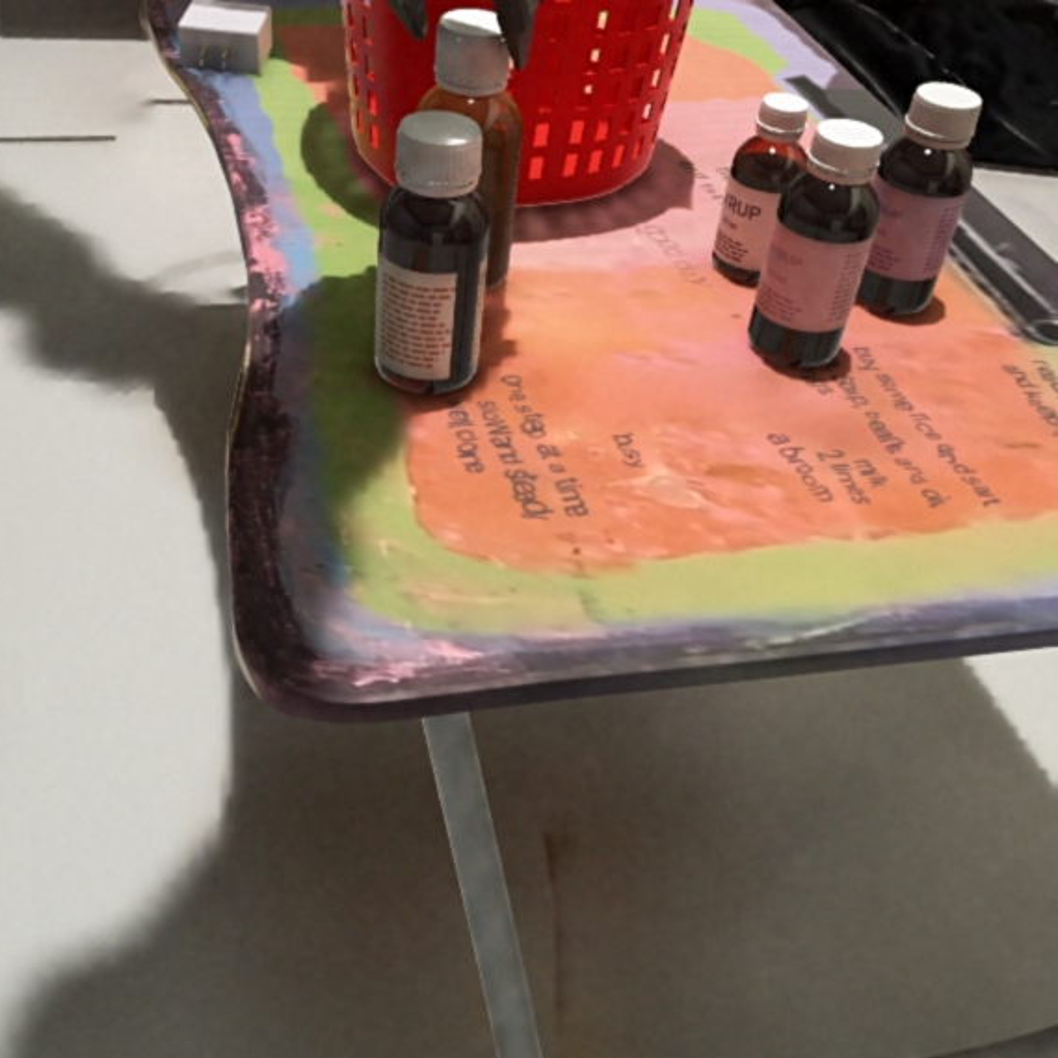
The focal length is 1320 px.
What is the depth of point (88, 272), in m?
1.104
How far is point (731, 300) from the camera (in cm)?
63.0
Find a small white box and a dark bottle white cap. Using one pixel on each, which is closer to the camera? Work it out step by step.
Small white box: pixel (235, 51), depth ~ 77.5 cm
Dark bottle white cap: pixel (419, 231), depth ~ 50.4 cm
Depths: 50.4 < 77.5
Closer to the camera: dark bottle white cap
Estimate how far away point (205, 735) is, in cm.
74.9
